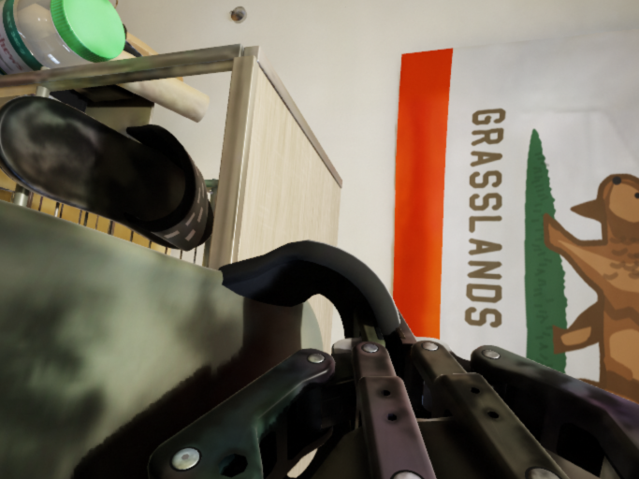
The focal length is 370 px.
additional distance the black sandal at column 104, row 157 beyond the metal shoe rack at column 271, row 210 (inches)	2.9
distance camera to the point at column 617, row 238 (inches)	31.5
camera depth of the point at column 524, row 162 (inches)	34.9
